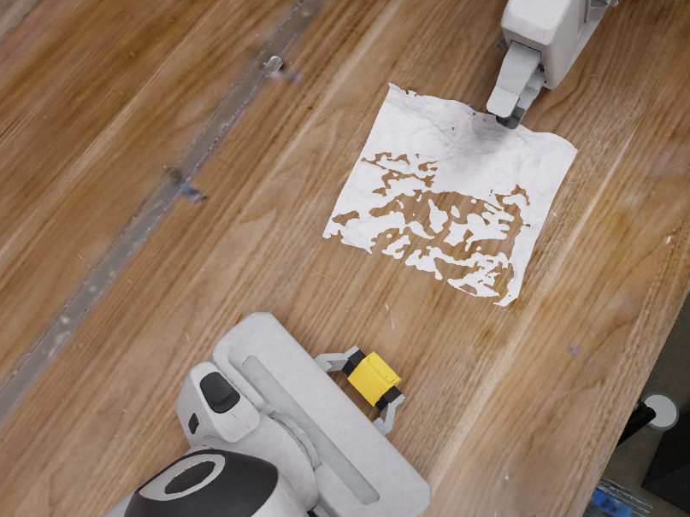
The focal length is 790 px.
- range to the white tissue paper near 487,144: 77.7 cm
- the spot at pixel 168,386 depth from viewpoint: 68.6 cm
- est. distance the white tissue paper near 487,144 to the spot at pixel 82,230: 40.3 cm
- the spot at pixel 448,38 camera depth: 84.6 cm
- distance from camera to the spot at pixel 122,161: 78.3 cm
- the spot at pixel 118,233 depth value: 74.9 cm
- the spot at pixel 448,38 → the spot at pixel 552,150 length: 17.4 cm
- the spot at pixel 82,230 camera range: 75.1 cm
